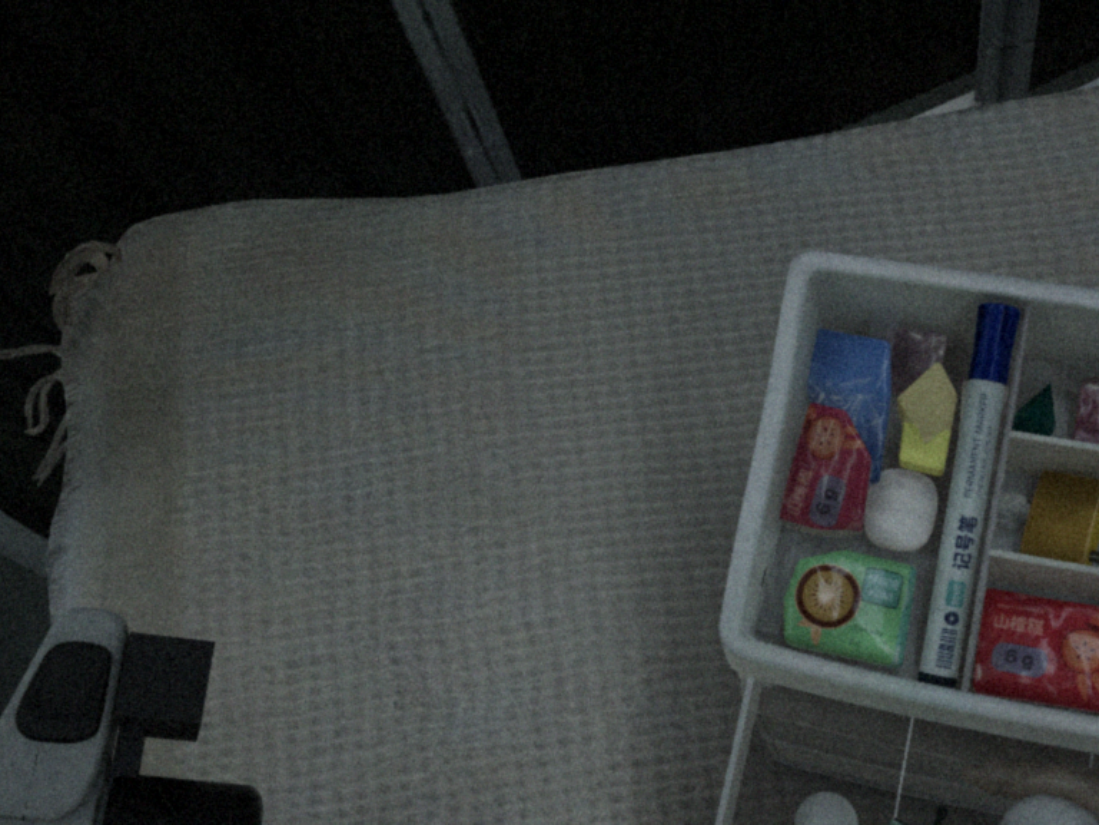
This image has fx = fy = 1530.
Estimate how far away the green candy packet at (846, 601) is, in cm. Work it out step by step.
Physical span ≈ 5.8 cm
Edge pixels: (761, 582), (910, 616)
Span in the image = √((910 - 761)² + (616 - 582)²) = 153 px
Distance from the camera = focal length × physical span / span in the image = 1530 × 5.8 / 153 = 58.0 cm
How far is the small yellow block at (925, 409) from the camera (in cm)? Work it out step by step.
Physical span ≈ 4.2 cm
Edge pixels: (915, 471), (933, 363)
Span in the image = √((933 - 915)² + (471 - 363)²) = 109 px
Distance from the camera = focal length × physical span / span in the image = 1530 × 4.2 / 109 = 59.0 cm
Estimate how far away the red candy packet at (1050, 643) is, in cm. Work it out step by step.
Physical span ≈ 3.8 cm
Edge pixels: (1041, 702), (1057, 600)
Span in the image = √((1057 - 1041)² + (702 - 600)²) = 103 px
Distance from the camera = focal length × physical span / span in the image = 1530 × 3.8 / 103 = 56.4 cm
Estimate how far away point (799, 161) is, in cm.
88.4
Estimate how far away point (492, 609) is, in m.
0.800
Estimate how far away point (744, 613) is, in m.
0.563
